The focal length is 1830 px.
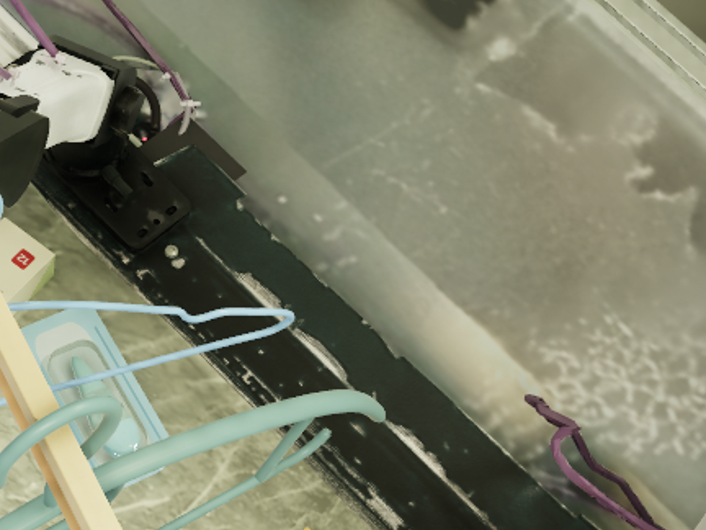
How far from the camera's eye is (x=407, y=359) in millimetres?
1474

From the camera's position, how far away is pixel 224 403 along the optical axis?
1425 millimetres

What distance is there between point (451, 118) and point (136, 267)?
324 mm

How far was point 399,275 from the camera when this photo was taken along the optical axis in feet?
4.968

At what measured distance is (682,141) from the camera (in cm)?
165.4

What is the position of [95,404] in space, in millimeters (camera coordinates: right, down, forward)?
(-104, 56, 735)

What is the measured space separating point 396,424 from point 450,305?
0.408ft

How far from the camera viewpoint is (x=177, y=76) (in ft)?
5.140

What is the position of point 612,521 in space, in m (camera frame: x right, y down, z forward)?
(0.203, 0.201, 1.433)

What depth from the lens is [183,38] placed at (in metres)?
1.600

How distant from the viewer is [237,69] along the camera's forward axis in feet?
5.229

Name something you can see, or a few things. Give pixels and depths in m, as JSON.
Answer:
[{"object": "wooden clothes rack", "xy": [67, 486], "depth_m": 0.722}]

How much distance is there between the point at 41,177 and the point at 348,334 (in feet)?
0.929

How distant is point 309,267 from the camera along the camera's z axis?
4.926 ft

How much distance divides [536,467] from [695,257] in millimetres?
264
